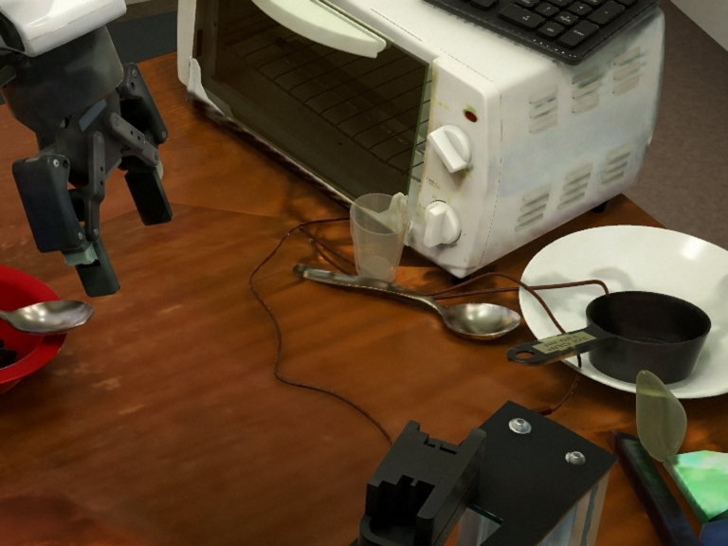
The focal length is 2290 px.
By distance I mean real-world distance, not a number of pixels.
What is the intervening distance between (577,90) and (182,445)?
434mm

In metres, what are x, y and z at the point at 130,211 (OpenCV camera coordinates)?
(-0.199, -0.052, 1.953)

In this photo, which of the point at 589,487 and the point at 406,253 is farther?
the point at 406,253

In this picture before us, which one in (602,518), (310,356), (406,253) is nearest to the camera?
(602,518)

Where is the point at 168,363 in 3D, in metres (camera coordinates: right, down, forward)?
(-0.154, 0.071, 1.801)

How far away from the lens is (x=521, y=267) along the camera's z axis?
194.2cm

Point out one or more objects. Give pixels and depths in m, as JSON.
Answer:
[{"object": "silver spoon", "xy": [63, 323], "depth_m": 1.743}, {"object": "black measuring cup", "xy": [666, 345], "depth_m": 1.783}, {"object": "clear cup", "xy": [373, 242], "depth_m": 1.860}]

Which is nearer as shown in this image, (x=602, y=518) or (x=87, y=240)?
(x=87, y=240)

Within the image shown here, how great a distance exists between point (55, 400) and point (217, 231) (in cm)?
25.5

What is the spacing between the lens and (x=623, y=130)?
1.929 m

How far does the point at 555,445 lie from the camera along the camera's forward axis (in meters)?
1.365

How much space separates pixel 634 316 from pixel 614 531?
22.9 centimetres

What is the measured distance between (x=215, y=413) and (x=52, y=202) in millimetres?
431

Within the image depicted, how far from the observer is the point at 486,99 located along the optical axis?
1.780 metres

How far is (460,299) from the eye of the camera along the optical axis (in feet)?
6.234

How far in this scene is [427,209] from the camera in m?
1.871

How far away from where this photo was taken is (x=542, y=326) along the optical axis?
1847 millimetres

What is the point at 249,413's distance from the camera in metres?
1.764
